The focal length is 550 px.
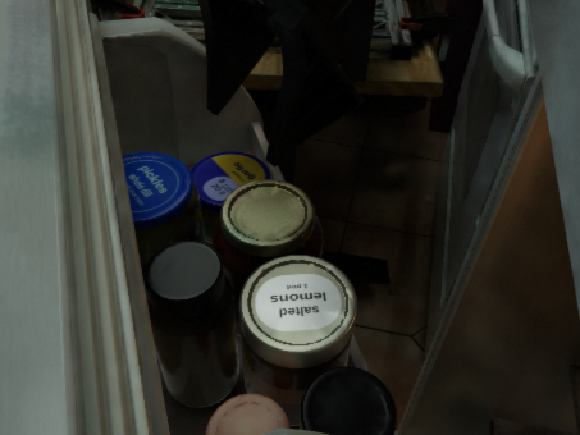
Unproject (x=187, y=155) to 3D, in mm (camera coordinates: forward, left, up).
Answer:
(521, 95, 58)

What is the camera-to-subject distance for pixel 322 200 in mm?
1715

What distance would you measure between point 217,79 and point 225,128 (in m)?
0.09

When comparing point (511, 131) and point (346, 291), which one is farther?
point (511, 131)

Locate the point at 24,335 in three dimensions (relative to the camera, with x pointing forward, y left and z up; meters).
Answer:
(0.189, 0.086, -0.038)

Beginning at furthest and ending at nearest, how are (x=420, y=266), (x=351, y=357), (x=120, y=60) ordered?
(x=420, y=266)
(x=120, y=60)
(x=351, y=357)

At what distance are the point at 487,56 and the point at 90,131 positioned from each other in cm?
110.6

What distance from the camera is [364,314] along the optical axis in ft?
4.73

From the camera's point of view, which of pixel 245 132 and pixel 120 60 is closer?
pixel 120 60

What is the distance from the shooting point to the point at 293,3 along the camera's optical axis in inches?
12.03

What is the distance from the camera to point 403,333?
4.606ft

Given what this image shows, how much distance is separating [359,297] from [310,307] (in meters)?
1.19

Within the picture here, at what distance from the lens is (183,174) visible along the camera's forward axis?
0.37 metres

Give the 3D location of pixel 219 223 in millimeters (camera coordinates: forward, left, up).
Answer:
(361, 45, -3)

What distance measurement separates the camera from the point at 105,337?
20.1 centimetres

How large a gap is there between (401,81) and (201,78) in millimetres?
557

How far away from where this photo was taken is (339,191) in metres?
1.74

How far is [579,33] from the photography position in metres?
0.22

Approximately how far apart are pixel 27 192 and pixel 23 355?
76 mm

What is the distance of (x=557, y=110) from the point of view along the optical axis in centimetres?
23.4

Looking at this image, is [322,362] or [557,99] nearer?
[557,99]

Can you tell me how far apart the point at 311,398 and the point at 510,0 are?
0.97 m

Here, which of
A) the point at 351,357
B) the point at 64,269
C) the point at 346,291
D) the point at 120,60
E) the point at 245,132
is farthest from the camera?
the point at 245,132
